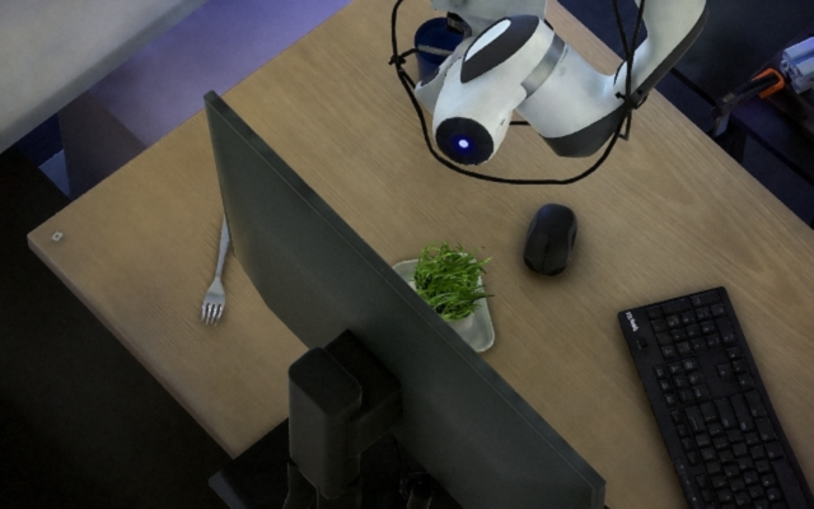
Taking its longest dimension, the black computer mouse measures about 10 cm.
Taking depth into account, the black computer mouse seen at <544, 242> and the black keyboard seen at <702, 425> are 31 cm apart.
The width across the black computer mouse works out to 6 cm.
